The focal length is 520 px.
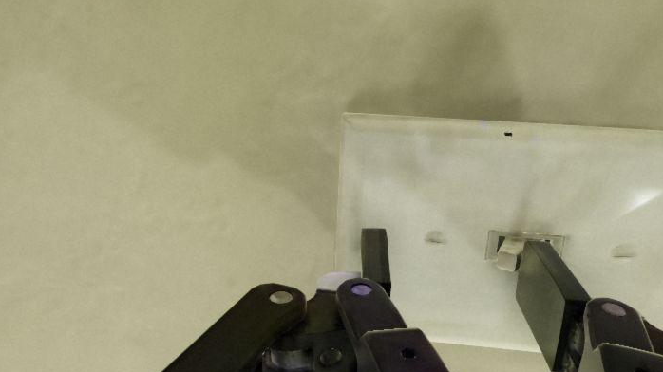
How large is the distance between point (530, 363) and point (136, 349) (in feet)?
0.50

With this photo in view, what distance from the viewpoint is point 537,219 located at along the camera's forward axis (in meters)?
0.17

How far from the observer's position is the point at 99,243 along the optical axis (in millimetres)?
199

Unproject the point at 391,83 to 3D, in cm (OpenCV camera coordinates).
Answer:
(1.9, -3.3, 16.7)

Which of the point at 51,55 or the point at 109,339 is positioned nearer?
the point at 51,55

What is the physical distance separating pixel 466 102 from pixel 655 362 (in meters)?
0.09

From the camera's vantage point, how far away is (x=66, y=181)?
193 millimetres

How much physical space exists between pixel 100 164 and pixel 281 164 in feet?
0.22

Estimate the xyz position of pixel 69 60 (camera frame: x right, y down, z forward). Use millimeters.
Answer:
(-90, -43, 178)

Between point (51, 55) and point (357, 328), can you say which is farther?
point (51, 55)

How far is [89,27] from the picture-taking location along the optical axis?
0.571ft

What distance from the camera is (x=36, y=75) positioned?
181mm

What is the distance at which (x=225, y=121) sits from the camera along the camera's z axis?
0.18 m

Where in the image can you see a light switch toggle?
(509,245)

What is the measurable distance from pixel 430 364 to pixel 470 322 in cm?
9.9

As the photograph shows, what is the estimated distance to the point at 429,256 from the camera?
0.18 meters

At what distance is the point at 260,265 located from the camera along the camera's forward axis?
19.3cm

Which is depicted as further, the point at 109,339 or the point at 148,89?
the point at 109,339
